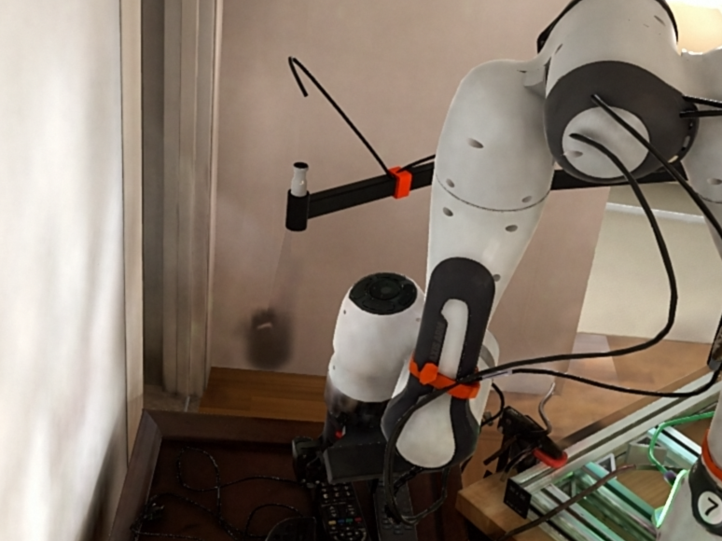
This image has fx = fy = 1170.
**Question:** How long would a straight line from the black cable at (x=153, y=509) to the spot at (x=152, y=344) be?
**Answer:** about 1.28 m

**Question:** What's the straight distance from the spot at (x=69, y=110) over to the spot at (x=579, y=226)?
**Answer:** about 1.66 m

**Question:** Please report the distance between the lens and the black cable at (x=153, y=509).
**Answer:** about 1.41 m

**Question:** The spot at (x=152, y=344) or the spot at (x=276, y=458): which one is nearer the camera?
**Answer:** the spot at (x=276, y=458)

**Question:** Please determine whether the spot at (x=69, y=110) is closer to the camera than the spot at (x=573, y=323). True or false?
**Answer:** true

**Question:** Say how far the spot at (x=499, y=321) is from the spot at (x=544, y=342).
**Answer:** about 0.13 m

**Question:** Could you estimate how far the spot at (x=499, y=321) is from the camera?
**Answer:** about 2.74 m

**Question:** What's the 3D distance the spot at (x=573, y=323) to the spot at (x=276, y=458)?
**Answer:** about 1.35 m

